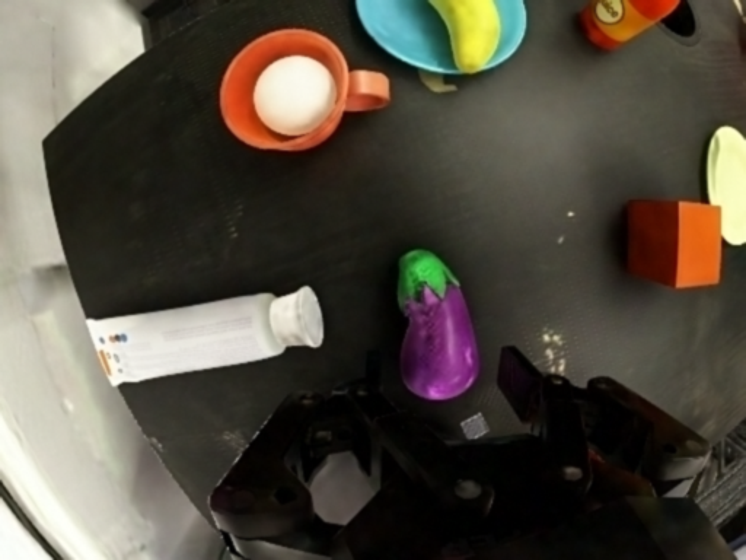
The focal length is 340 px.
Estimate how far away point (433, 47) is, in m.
0.157
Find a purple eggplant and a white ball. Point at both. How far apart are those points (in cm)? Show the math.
Purple eggplant: at (433, 292), depth ≈ 15.6 cm
White ball: at (299, 104), depth ≈ 13.2 cm
Gap across the image ≈ 10.0 cm
Depth gap = 15.6 − 13.2 = 2.4 cm
Straight-line distance = √(gap across the image² + depth gap²) = √(10.0² + 2.4²) = 10.3 cm
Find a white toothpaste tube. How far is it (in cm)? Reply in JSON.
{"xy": [246, 339], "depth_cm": 15.9}
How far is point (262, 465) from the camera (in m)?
0.074
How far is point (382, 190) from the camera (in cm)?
17.7
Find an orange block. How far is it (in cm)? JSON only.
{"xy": [689, 241], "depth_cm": 12.9}
